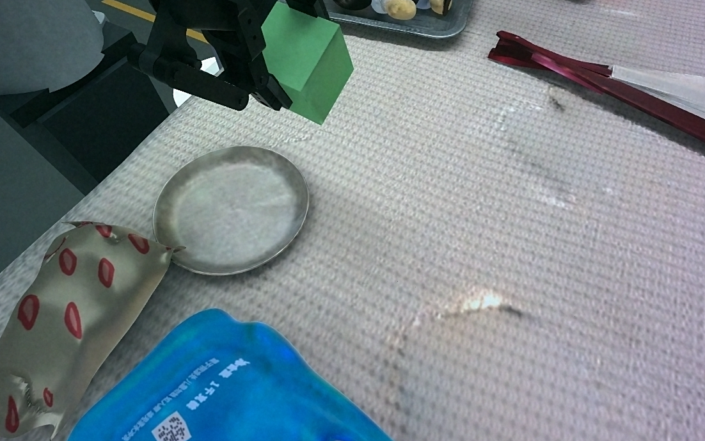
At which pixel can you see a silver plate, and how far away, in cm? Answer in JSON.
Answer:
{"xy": [249, 190], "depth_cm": 36.1}

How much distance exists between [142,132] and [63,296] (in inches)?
13.91

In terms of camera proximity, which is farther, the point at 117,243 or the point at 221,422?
the point at 117,243

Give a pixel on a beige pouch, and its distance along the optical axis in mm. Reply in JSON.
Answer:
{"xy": [102, 303], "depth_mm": 253}

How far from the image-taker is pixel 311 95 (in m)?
0.24

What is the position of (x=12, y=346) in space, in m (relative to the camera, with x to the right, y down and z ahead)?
(-0.212, 0.078, 0.234)

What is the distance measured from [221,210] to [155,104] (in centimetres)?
29.1

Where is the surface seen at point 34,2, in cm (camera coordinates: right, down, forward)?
(-31.9, -21.8, 37.3)

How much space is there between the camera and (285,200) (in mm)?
355

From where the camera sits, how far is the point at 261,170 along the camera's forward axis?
14.74 inches

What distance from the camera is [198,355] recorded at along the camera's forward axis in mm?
217

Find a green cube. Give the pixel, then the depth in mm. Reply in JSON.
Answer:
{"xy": [322, 66], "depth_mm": 237}

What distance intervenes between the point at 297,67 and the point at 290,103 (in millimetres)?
29

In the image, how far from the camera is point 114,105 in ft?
1.58

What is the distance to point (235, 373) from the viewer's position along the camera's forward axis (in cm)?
21.2

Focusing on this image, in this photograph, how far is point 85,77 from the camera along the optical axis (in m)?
0.44

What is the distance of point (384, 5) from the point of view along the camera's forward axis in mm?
478

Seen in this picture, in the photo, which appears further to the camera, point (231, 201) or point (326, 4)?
point (326, 4)

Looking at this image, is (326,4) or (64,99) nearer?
(64,99)

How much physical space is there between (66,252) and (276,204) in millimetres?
162
